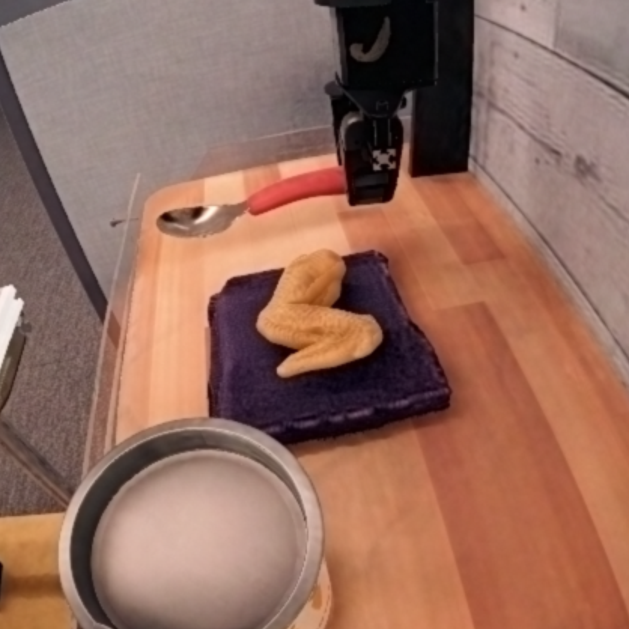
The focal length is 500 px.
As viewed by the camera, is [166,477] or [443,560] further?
[443,560]

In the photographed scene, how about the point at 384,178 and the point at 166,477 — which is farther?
the point at 384,178

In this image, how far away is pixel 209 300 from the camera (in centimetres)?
27.0

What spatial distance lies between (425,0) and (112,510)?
0.23 meters

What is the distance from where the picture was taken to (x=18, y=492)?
29.89 inches

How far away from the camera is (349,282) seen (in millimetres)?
252

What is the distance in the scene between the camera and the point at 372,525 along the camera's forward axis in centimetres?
17.7

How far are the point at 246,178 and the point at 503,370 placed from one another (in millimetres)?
246

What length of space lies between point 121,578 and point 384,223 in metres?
0.26

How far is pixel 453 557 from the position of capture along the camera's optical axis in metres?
0.16

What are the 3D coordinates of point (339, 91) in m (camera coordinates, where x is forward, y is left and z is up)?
(0.234, -0.013, 0.112)

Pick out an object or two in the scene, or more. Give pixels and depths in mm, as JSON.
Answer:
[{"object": "brown chicken wing", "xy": [334, 337], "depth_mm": 207}, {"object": "spoon", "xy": [209, 223], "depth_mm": 260}]

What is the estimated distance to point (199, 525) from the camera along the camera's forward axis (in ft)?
0.37

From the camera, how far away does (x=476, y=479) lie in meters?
0.19

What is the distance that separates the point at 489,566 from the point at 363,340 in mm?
102

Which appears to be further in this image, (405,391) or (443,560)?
(405,391)

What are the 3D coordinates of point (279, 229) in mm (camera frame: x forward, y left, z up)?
(319, 23, 55)

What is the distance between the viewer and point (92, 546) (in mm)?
111
